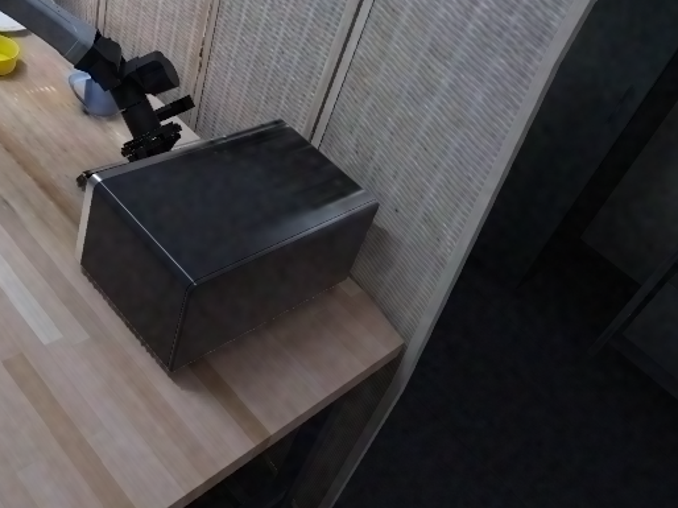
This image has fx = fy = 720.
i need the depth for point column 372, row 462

In camera coordinates, point column 372, row 462 has a depth of 2.08 m.

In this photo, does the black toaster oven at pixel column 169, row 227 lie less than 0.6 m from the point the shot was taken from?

No.

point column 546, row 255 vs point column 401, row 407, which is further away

Between point column 546, row 255 and point column 401, row 407, the greater distance from the camera belongs to point column 546, row 255.

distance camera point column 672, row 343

The camera sees point column 672, row 343 at a depth of 2.54 m.

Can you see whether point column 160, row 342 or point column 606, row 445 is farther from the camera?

Of point column 160, row 342 and point column 606, row 445, the one with the larger depth is point column 606, row 445.

